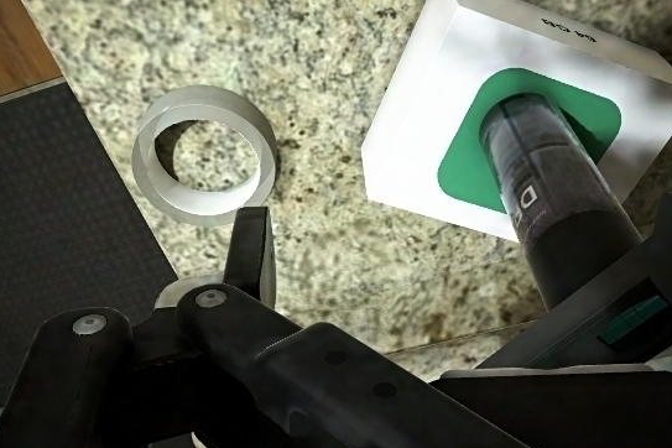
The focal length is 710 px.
Please report the distance between the lens and the tape roll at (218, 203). Give it in meters. Digits only. 0.523
What's the lateral misalignment of the tape roll relative to the jaws (meters)? 0.104 to the left
How far is the point at (312, 188) laterally from where the fingertips are (meters)? 0.035 to the left
If we only count the gripper's forward direction, how far is the bottle at pixel (521, 167) from the fingertips (meters)? Digits only. 0.186
How far in front of the tool tip does the point at (113, 47) sit along the gripper's axis, ignoring sideways offset (meters)? Digits only. 0.323
can u tell if the bottle at pixel (521, 167) is left or right of gripper right
Tell me the sideways distance I'd have to cover to line up with the point at (79, 41). Give it in meters. 0.186 to the left
How far does the hand need to go straight ahead to be even with the point at (79, 41) (meters)? Digits only. 0.322
